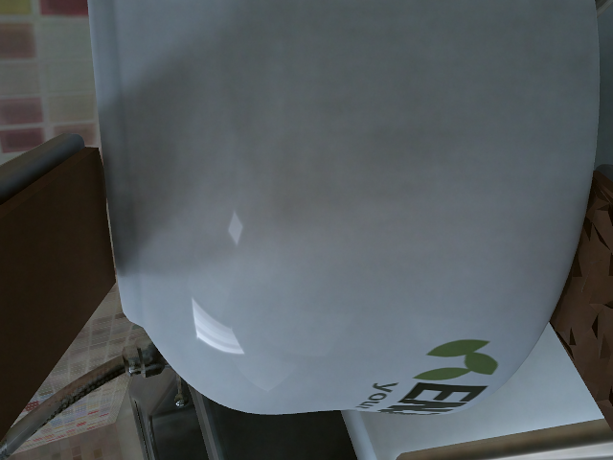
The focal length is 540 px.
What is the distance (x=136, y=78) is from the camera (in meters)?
0.08

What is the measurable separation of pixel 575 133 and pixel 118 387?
1106 mm

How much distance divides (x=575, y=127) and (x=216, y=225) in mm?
50

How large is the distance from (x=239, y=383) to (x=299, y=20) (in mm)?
58

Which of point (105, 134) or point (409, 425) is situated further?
point (409, 425)

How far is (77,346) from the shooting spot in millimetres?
694

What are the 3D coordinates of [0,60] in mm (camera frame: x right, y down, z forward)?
(-135, -74, 239)

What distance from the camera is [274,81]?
0.220 ft

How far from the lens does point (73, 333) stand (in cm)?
7.9

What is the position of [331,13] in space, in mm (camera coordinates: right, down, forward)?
(3, -27, 67)

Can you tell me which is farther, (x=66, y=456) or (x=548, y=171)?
(x=66, y=456)

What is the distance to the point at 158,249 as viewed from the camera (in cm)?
8.2

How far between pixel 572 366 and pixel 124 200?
0.12 m

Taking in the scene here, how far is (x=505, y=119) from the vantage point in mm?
71

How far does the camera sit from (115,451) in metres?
1.50

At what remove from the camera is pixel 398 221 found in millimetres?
74
